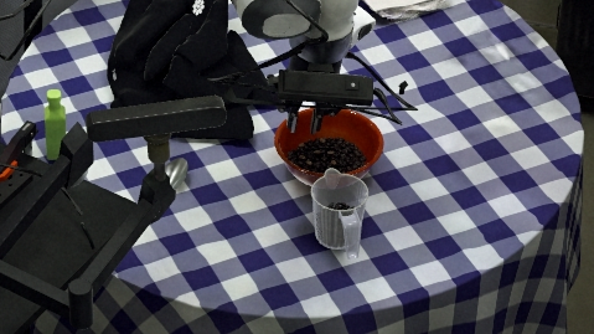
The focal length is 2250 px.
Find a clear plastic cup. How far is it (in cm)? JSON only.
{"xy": [334, 231], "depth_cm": 325.2}
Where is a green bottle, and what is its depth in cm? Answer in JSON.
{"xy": [58, 127], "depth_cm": 339.9}
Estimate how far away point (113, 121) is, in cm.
279.7
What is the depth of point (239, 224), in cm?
332.7
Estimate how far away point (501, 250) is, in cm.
328.1
